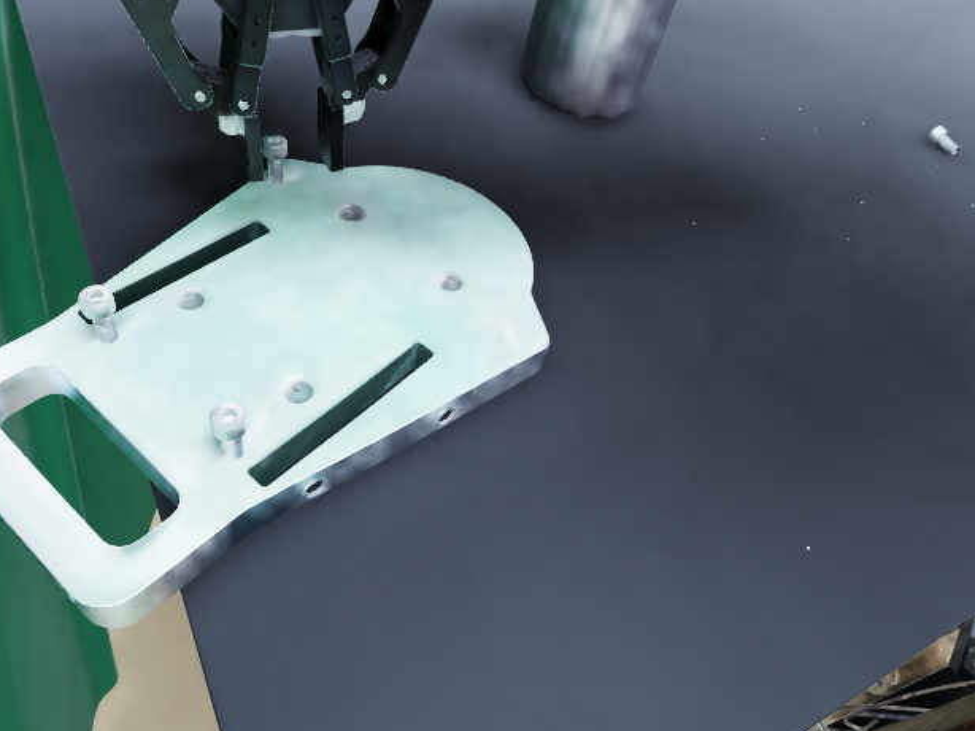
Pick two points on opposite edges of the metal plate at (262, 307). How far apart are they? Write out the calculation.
Physical size ≈ 27.4 cm
Edges: (1, 520), (500, 209)
Size in pixels = √((500 - 1)² + (520 - 209)²) = 588 px
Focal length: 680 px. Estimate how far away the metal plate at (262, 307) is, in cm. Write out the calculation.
Distance = focal length · physical size / size in pixels = 680 · 27.4 / 588 = 31.7 cm
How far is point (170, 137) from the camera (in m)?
0.413
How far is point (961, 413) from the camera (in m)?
0.367
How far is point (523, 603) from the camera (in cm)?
26.2
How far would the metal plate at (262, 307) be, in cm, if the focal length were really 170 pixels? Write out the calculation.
Distance = focal length · physical size / size in pixels = 170 · 27.4 / 588 = 7.9 cm
